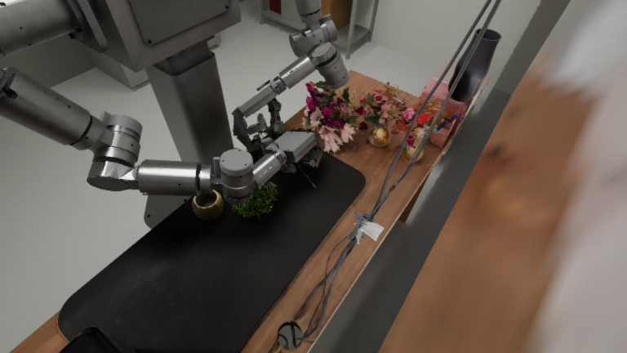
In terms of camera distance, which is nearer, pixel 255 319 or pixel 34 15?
pixel 34 15

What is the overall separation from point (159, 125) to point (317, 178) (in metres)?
1.637

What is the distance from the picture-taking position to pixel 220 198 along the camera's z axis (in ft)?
2.741

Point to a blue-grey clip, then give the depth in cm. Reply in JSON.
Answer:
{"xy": [360, 235], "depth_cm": 71.2}

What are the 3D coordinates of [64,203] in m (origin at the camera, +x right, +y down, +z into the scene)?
(-1.357, 0.149, 1.742)

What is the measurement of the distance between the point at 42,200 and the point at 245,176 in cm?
174.0

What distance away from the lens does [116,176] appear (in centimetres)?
62.3

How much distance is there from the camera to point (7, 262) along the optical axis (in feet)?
4.986

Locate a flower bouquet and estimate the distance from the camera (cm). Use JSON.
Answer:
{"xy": [379, 100], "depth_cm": 94.6}

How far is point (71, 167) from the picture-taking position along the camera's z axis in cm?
190.3

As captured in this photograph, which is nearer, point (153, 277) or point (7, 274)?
point (153, 277)

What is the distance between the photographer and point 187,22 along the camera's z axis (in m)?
0.707

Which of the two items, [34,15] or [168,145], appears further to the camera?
[168,145]

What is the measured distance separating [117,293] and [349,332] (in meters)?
0.985

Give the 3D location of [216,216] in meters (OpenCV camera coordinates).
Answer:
(-0.254, 0.104, 0.842)

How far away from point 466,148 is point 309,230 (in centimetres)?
170.8

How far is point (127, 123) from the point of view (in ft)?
2.213

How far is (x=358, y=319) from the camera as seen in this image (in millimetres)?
1426

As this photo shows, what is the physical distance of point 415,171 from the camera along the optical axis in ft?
3.327
